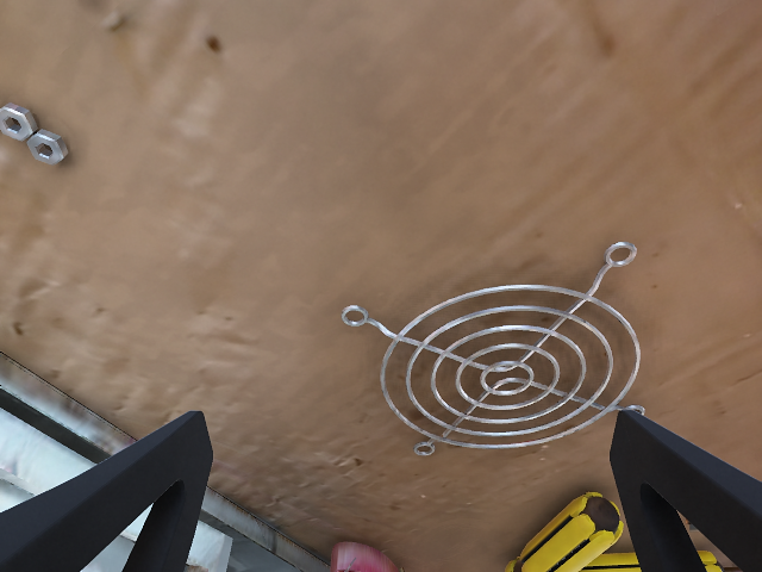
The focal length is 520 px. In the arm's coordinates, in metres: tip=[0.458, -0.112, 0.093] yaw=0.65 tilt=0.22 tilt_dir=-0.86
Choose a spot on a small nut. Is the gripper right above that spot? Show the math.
Small nut: pixel (16, 132)
Where the gripper would land: (403, 299)
Gap right in the image ≈ -0.085 m
Gap up in the image ≈ 0.055 m
Image right, in the arm's axes = (cos(yaw), sin(yaw)) = (cos(0.65), sin(0.65)) = (0.796, 0.605)
Image up, in the arm's axes = (-sin(yaw), cos(yaw)) = (-0.605, 0.796)
Move = gap right × image right + gap up × image up = -0.085 × (0.796, 0.605) + 0.055 × (-0.605, 0.796) = (-0.101, -0.008) m
New position = tip + move = (0.458, -0.112) + (-0.101, -0.008) = (0.357, -0.120) m
Length of the move = √((-0.101)² + (-0.008)²) = 0.101 m
Lined up (within 0.02 m)? 0.101 ≥ 0.02, so no
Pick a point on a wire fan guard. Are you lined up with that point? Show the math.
Wire fan guard: pixel (510, 365)
Where the gripper would land: (403, 299)
Gap right in the image ≈ 0.031 m
Gap up in the image ≈ -0.022 m
Image right, in the arm's axes = (cos(yaw), sin(yaw)) = (cos(0.65), sin(0.65)) = (0.796, 0.605)
Image up, in the arm's axes = (-sin(yaw), cos(yaw)) = (-0.605, 0.796)
Move = gap right × image right + gap up × image up = 0.031 × (0.796, 0.605) + (-0.022) × (-0.605, 0.796) = (0.038, 0.001) m
New position = tip + move = (0.458, -0.112) + (0.038, 0.001) = (0.496, -0.111) m
Length of the move = √(0.038² + 0.001²) = 0.038 m
Lined up (within 0.02 m)? 0.038 ≥ 0.02, so no
